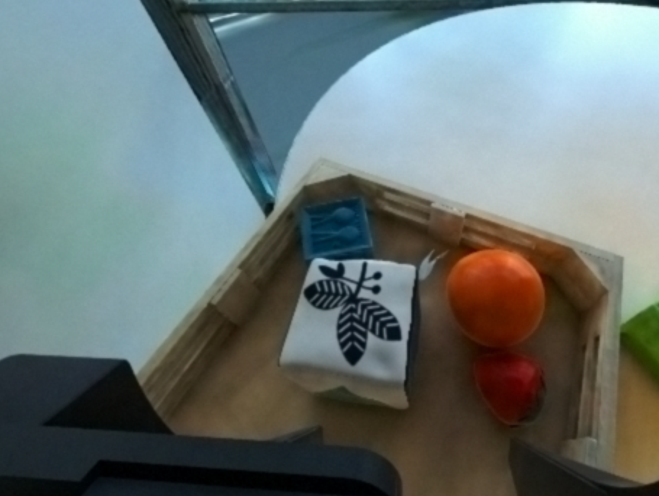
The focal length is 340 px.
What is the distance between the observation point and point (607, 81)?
1.298 ft

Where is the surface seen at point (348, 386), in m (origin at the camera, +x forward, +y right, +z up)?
(0.215, 0.016, -0.077)

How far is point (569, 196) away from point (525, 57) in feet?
0.96

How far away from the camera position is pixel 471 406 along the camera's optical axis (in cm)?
25.2

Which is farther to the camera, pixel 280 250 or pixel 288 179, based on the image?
pixel 288 179

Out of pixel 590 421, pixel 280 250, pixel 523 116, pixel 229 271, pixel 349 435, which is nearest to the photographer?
pixel 590 421

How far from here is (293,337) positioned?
0.739 feet

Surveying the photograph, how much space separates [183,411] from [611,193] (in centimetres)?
44.5

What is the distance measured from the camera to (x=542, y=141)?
1.196ft

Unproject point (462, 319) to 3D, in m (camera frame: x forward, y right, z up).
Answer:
(0.238, 0.099, -0.048)

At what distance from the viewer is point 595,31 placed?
461mm

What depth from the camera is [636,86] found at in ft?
1.25

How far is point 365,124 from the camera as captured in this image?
1.430 feet

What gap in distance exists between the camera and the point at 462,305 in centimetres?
23.3

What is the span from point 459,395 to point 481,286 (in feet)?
0.29

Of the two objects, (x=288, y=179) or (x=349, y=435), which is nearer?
(x=349, y=435)

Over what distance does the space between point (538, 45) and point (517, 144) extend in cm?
25.8
